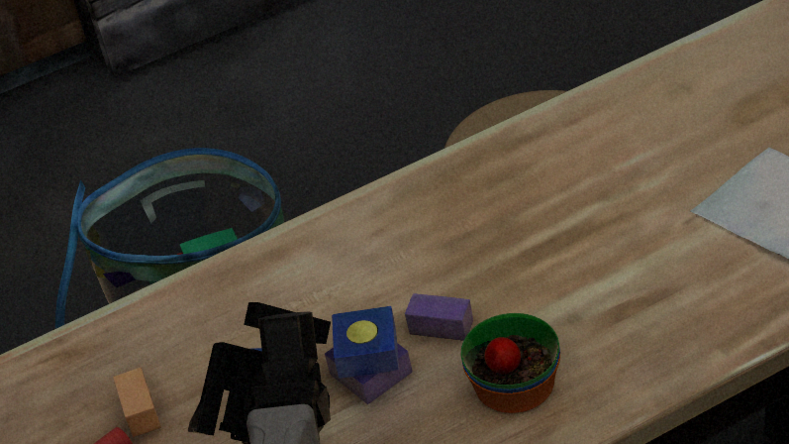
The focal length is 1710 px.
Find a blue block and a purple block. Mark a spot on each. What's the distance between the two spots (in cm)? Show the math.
Blue block: at (380, 355), depth ≈ 208.1 cm
Purple block: at (421, 319), depth ≈ 216.7 cm
Gap in the image plane ≈ 6.4 cm
Depth gap = 216.7 - 208.1 = 8.6 cm
Total distance = √(gap in the image plane² + depth gap²) = √(6.4² + 8.6²) = 10.7 cm
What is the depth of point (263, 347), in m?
1.791
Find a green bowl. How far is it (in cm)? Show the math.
Position in the image: (538, 326)
Edges: (461, 351), (559, 351)
Size in the image = 559 - 461 = 98 px
Real size ≈ 11.8 cm
Depth = focal length × real size / size in the image = 1710 × 11.8 / 98 = 205.9 cm
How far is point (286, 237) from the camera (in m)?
2.355
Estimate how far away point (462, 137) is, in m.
2.960
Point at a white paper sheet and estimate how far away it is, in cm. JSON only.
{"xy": [769, 187], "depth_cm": 230.6}
